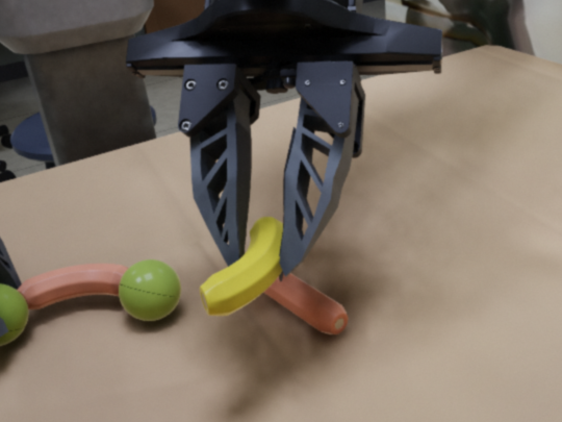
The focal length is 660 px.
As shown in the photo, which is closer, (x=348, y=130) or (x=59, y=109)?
(x=348, y=130)

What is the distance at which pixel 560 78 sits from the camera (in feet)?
2.12

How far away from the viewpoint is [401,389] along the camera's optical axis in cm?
31.2

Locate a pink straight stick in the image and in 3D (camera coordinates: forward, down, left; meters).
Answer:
(310, 298), at (0.353, 0.047, -0.016)

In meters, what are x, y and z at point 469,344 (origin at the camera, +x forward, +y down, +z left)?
(0.334, 0.068, -0.097)

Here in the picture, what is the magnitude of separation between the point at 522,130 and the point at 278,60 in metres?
0.32

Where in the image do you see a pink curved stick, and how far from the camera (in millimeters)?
(96,277), 383 millimeters

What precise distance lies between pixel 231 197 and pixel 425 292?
0.468ft

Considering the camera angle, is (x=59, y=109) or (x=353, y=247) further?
(x=59, y=109)

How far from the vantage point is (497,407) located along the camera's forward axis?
296 millimetres

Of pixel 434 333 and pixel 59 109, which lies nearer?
pixel 434 333

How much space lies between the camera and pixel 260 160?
1.801ft

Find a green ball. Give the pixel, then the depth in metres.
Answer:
(144, 293), 0.357 metres

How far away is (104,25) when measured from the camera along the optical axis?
599mm

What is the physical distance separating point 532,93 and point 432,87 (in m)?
0.10

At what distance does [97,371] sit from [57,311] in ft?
0.22

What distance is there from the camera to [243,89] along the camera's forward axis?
309 mm

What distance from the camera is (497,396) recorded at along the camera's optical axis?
11.88 inches

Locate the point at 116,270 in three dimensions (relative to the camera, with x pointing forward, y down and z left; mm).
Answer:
(382, 34, 94)

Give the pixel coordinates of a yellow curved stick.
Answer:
[236,276]

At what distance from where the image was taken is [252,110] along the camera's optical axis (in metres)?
0.32
